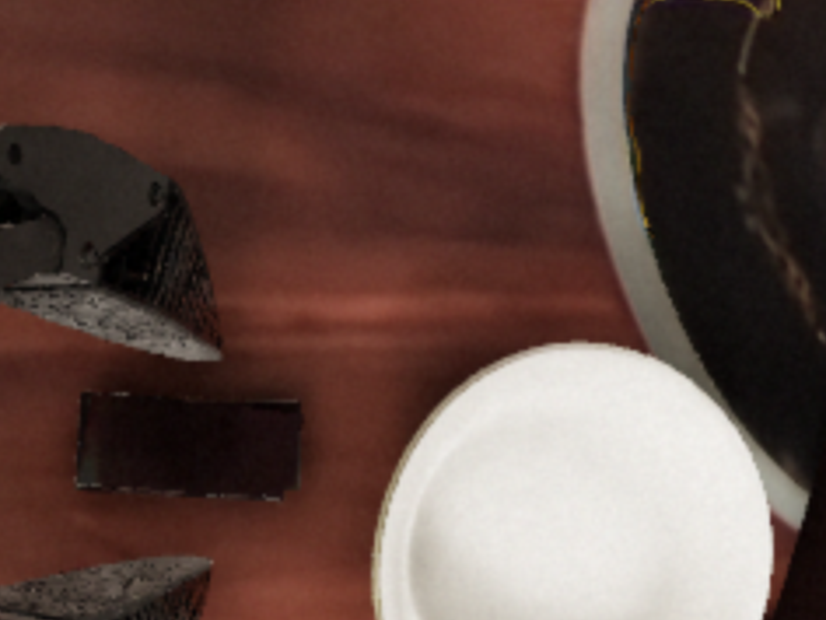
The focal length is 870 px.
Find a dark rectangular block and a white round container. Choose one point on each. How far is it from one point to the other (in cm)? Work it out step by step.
Dark rectangular block: at (138, 457), depth ~ 20.3 cm
White round container: at (551, 579), depth ~ 24.2 cm
Offset in the image plane ~ 11.2 cm
Depth offset = 24.2 - 20.3 = 3.9 cm
Straight-line distance = sqrt(offset in the image plane**2 + depth offset**2) = sqrt(11.2**2 + 3.9**2) = 11.9 cm
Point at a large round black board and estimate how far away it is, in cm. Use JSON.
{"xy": [743, 173], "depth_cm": 28.8}
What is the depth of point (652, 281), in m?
0.268
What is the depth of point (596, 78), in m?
0.269
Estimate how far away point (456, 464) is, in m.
0.232
